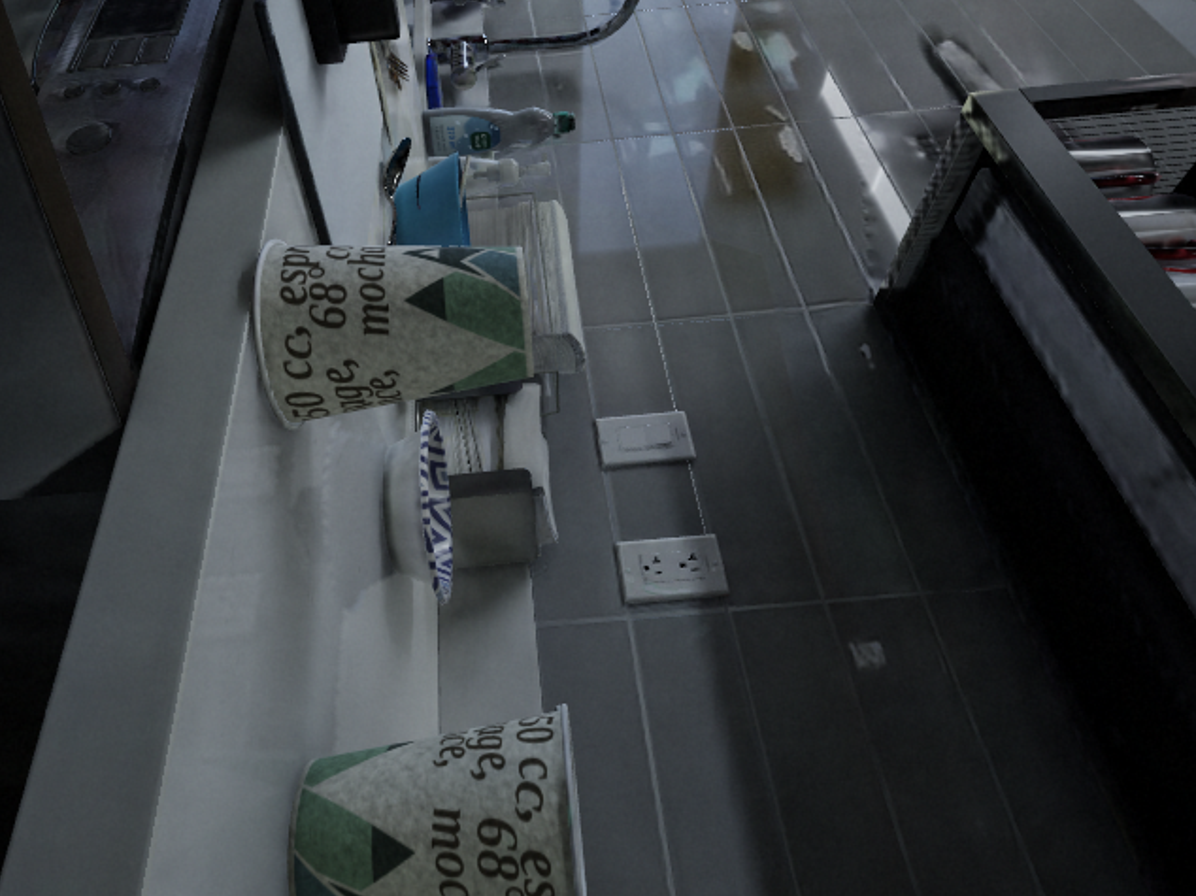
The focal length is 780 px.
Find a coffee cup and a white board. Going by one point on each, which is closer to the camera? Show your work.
Coffee cup: pixel (521, 872), depth ≈ 29.2 cm
White board: pixel (340, 119), depth ≈ 51.1 cm
Depths: 29.2 < 51.1
Closer: coffee cup
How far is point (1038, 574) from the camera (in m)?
0.81
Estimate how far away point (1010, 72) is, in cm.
137.0
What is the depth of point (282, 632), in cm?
32.6
